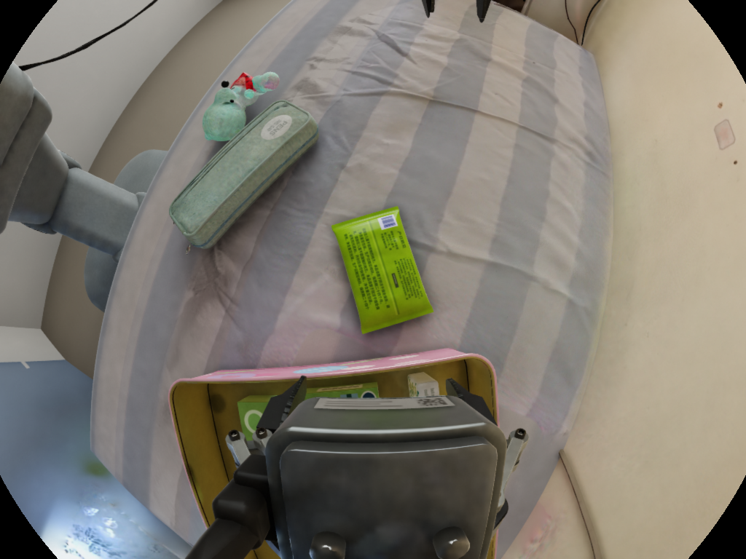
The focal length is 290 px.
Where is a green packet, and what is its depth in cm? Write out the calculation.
Location: (378, 261)
Endpoints: (364, 215), (398, 323)
Size in pixels = √((398 − 364)² + (323 − 215)²) = 113 px
Real size ≈ 10.9 cm
Distance = focal length × real size / size in pixels = 290 × 10.9 / 113 = 28.0 cm
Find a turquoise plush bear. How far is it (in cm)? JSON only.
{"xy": [233, 119], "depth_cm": 27.5}
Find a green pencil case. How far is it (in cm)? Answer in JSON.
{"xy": [262, 162], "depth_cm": 26.1}
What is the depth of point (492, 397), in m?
0.20
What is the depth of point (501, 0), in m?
0.43
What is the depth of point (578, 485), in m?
0.20
